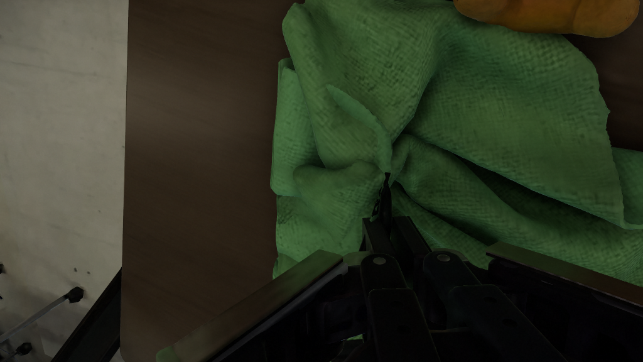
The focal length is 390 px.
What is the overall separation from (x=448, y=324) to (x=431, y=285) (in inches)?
0.72

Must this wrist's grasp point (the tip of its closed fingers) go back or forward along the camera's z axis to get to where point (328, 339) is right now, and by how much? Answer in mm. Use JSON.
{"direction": "back", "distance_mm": 53}

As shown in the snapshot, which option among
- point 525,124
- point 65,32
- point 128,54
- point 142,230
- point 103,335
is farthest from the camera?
point 65,32

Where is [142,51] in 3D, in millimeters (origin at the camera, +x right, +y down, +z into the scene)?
(-112, -81, 246)

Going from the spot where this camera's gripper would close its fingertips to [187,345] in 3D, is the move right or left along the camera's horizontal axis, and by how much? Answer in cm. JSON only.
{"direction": "left", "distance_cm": 5.6}

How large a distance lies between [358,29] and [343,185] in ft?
0.22

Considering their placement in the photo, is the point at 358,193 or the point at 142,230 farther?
the point at 142,230

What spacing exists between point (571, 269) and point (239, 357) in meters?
0.09

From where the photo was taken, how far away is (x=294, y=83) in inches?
7.01

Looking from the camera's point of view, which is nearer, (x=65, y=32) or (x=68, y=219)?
(x=65, y=32)

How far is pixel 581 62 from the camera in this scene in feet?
0.48

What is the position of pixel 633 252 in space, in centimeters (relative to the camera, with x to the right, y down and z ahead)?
(13.2, 3.0, 16.7)

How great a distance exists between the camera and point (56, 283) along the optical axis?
1655 mm

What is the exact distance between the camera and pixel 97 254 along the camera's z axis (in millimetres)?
1491

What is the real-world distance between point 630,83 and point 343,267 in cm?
14.2

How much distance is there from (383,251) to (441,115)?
76 millimetres

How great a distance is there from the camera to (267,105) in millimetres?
225

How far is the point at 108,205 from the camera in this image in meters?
1.38

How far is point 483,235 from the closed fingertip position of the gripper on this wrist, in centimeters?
5.8

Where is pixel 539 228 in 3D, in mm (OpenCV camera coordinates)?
(94, 20, 170)

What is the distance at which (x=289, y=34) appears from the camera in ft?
0.57

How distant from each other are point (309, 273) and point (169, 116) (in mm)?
185

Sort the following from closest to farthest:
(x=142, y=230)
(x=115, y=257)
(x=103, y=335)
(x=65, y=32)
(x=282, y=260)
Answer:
(x=282, y=260) → (x=142, y=230) → (x=103, y=335) → (x=65, y=32) → (x=115, y=257)

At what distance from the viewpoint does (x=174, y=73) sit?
24.2 centimetres

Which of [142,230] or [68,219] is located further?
[68,219]

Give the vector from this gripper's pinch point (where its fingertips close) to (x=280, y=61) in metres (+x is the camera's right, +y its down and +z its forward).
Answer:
(-0.046, -0.080, 0.013)

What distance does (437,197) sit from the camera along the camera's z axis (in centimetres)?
18.8
